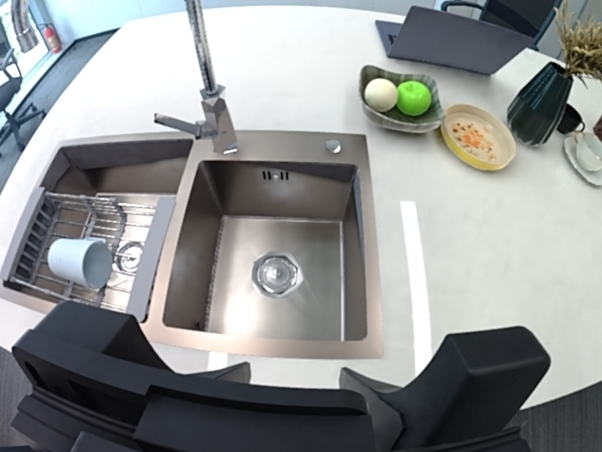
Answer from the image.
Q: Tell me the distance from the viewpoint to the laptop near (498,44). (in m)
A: 0.552 m
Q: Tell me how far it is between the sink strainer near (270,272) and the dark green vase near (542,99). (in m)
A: 0.717 m
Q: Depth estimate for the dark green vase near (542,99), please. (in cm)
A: 47.4 cm
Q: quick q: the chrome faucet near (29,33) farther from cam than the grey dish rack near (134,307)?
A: no
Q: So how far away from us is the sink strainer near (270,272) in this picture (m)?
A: 0.653 m
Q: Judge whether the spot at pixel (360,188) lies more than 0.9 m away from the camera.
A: no
